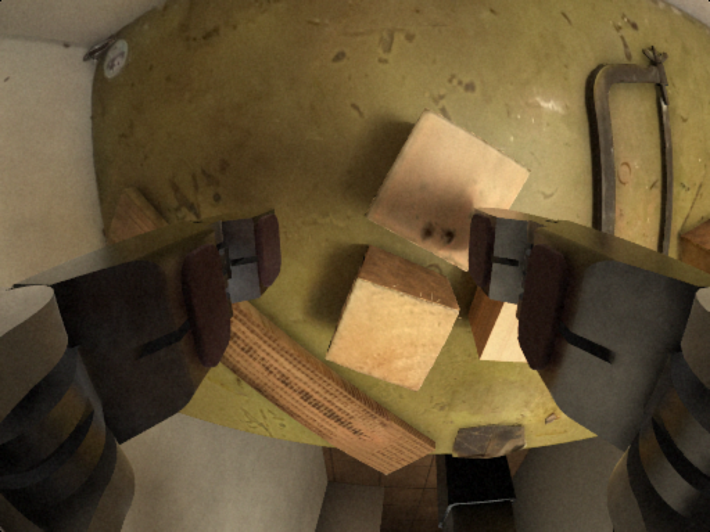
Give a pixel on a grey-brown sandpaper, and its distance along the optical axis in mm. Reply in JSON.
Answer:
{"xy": [477, 444], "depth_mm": 339}

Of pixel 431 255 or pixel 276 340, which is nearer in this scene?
pixel 431 255

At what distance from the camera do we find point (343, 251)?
277mm

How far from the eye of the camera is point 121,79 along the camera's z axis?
0.793 ft

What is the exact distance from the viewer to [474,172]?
0.539ft

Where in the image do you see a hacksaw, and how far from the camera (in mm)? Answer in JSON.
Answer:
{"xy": [603, 164], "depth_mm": 198}

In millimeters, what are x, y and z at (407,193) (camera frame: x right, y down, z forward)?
(31, -43, 174)

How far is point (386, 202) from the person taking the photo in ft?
0.584

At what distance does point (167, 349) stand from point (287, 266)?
0.785 ft

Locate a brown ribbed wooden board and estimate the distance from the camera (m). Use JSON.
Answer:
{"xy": [330, 420], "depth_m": 0.334}

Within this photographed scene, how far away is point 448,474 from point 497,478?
103mm

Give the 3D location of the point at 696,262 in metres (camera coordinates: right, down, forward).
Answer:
(0.383, -0.004, 0.185)

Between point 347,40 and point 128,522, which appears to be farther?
point 128,522

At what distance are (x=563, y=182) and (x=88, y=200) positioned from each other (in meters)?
0.537

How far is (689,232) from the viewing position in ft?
0.656

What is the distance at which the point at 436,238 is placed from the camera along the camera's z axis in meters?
0.181

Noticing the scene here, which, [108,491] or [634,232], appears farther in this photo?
[634,232]

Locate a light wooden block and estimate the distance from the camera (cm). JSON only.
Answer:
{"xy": [459, 164], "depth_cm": 16.4}

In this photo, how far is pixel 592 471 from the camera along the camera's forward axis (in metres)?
0.763

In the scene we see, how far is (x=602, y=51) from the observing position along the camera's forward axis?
0.169 m

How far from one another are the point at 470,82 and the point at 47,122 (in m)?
0.454
